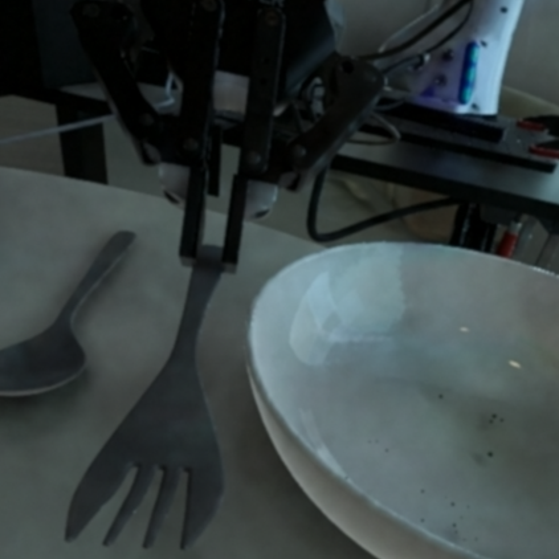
**what depth is point 245,23 at**
~23.3 cm

**does the grey fork @ 187,445 sit further than 7 cm away from the lens
Answer yes or no.**
yes

**Point 354,292 and point 417,486: which is further from the camera?**
point 354,292

**Given point 510,403 and point 509,508, return the one closer to the camera.**
point 509,508

**Which is farther from the spot the photo was taken from, point 264,4 or the white bowl @ 415,435?**
point 264,4

**How far does point 408,411 lie from the point of view of this shot?**
~20.2 cm

